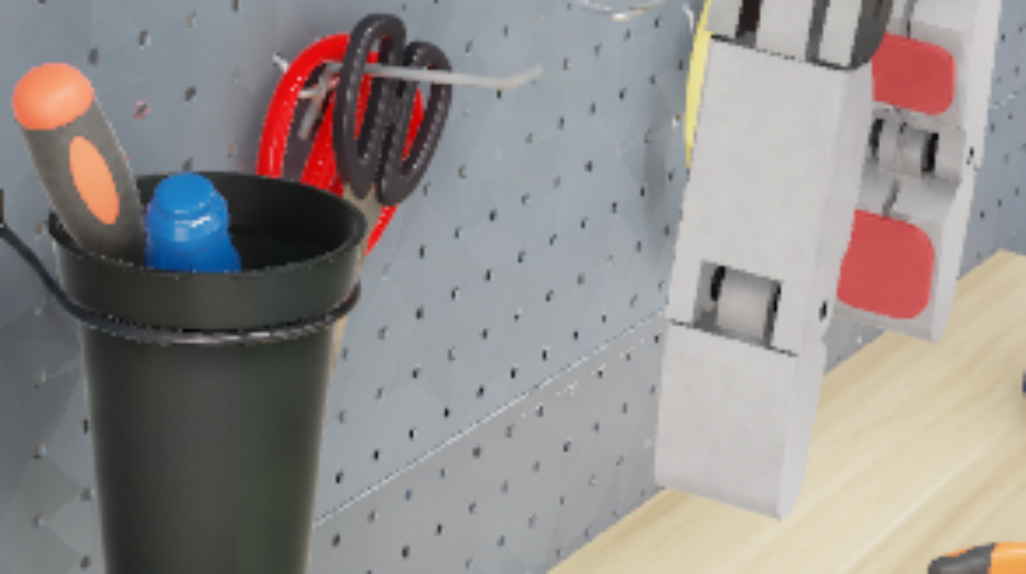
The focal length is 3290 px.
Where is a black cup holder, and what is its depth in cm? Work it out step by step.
Location: (169, 526)
Endpoints: (95, 470), (318, 470)
Apparent span = 318 - 95 = 223 px
Actual span ~ 6.6 cm
Depth = focal length * actual span / apparent span = 3290 * 6.6 / 223 = 97.4 cm
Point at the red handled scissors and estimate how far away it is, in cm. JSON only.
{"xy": [281, 92], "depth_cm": 110.5}
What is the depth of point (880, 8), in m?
0.79
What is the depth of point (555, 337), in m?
1.35
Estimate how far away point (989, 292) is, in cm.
176.5
